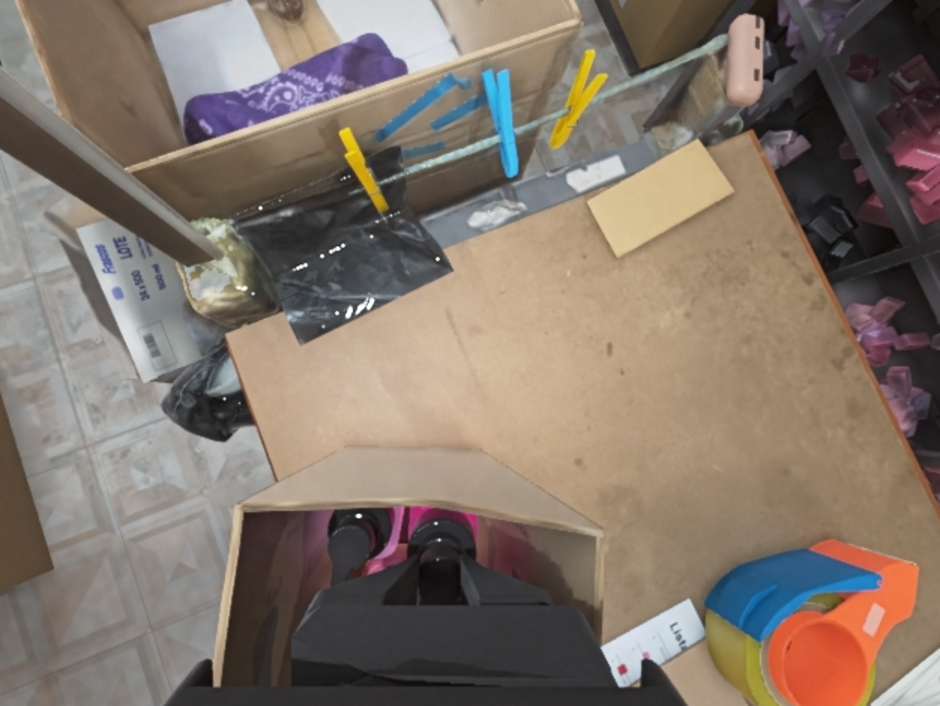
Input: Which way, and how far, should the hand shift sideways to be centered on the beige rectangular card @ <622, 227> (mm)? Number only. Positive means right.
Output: 177
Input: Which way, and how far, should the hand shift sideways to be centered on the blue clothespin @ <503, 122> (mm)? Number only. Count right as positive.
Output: 52
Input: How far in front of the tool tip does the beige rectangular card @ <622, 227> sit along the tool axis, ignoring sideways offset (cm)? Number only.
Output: 22.3
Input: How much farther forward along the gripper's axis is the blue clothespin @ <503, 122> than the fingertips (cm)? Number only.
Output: 18.6
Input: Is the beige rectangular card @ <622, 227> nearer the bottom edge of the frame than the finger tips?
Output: no
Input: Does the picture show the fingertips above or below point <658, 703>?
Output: above
